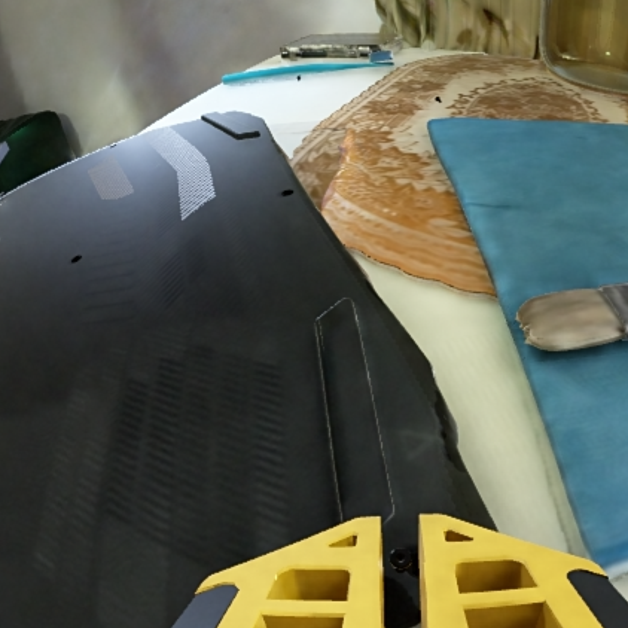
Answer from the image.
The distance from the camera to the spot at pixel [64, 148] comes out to 0.938 metres.
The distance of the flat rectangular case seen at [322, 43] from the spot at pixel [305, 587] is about 0.575 metres.
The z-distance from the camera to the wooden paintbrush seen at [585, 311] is 0.151 metres.
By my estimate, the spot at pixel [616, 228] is 0.199 metres from the camera.
